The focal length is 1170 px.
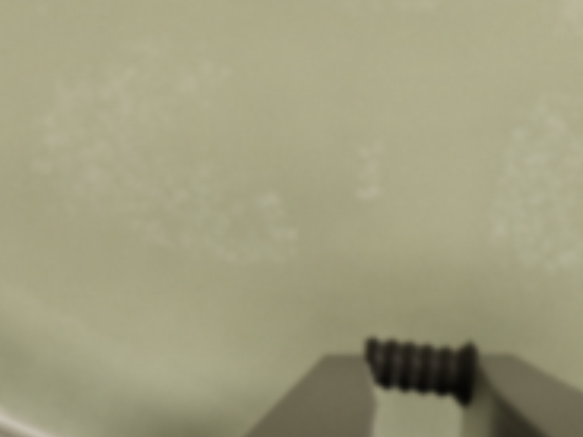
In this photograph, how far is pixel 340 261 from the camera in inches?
4.41

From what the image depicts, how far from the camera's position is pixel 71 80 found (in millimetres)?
99

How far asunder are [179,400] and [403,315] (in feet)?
0.09

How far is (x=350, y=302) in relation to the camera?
11.5 cm

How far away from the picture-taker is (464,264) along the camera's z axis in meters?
0.11

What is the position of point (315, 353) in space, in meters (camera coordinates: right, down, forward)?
(0.002, 0.014, 0.120)

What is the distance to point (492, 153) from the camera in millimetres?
104

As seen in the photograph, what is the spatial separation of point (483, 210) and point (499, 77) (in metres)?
0.01

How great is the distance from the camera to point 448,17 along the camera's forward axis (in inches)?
3.78

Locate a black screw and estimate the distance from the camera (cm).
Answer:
(432, 368), 10.3 cm

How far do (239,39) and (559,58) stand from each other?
0.03 meters

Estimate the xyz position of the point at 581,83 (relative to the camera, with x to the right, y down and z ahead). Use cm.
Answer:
(2.4, -1.1, 10.0)

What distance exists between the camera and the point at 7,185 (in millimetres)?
106

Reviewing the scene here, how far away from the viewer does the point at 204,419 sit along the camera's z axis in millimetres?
126
